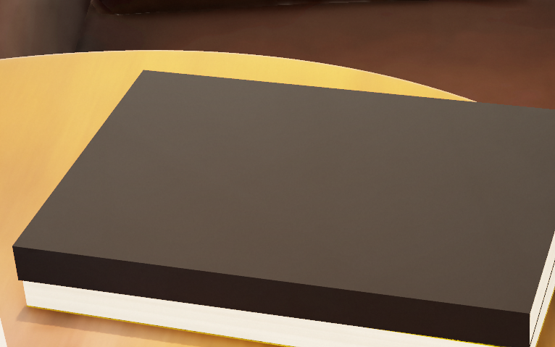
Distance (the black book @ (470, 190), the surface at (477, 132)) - 2in.
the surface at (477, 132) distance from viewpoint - 33in.
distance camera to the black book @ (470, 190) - 31in.
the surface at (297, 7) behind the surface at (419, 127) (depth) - 36in.
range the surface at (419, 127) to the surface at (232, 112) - 4in.
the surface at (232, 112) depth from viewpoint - 34in.
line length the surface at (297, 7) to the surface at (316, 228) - 39in.
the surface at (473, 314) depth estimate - 28in.
